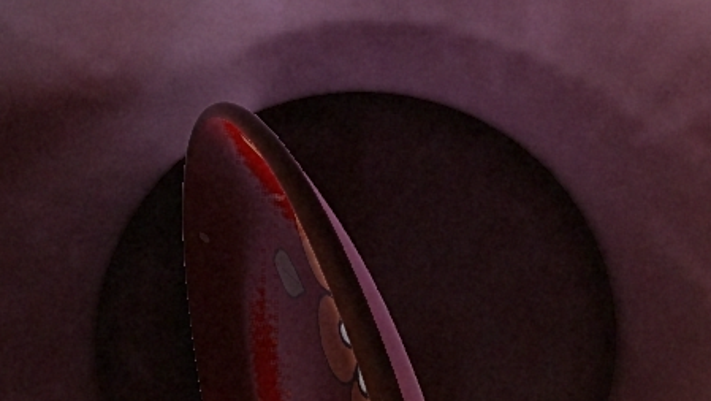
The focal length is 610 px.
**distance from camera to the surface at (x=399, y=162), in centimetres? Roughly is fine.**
Somewhere near 21 cm.

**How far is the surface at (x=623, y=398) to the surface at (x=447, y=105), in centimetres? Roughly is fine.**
I get 12 cm.

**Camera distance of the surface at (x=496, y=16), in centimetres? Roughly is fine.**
Close to 10 cm.

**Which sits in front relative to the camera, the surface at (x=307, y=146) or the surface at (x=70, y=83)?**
The surface at (x=70, y=83) is in front.

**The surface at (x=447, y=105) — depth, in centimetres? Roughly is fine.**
About 21 cm.

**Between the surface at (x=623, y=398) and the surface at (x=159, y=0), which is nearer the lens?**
That's the surface at (x=159, y=0).

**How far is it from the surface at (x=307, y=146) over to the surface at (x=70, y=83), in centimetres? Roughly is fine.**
Approximately 10 cm.

